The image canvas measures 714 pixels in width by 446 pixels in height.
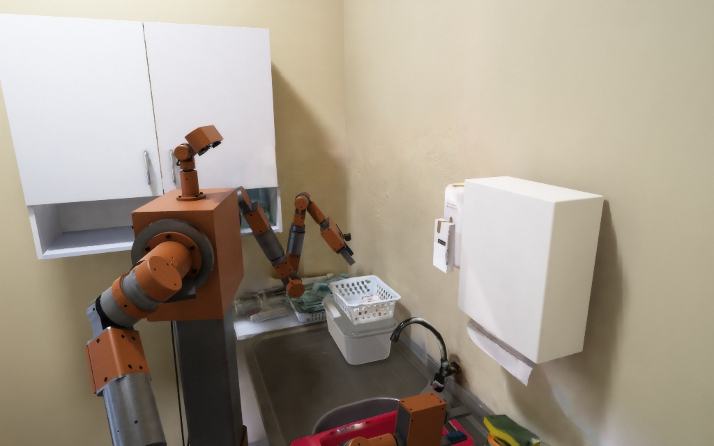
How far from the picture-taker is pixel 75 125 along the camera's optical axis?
1.271 metres

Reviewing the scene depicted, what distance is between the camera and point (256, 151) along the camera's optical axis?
148.3 centimetres

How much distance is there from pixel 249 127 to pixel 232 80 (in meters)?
0.153

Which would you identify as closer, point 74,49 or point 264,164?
point 74,49

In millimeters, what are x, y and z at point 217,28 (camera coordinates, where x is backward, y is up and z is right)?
(-1351, 598, -431)

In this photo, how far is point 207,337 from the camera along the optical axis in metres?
1.097

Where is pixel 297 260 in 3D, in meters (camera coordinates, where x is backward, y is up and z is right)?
(-1.630, -0.139, -0.222)

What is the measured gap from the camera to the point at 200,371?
44.10 inches

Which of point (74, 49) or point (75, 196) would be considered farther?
point (75, 196)

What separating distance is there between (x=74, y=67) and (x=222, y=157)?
0.467 meters

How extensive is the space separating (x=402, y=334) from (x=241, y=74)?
1.048m

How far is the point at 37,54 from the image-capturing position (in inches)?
47.23

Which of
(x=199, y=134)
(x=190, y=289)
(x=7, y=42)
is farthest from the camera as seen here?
(x=7, y=42)

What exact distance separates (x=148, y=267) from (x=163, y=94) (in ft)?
2.709

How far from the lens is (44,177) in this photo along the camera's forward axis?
4.175ft

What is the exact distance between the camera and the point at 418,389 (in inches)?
52.96

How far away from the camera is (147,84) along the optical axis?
131.6 cm
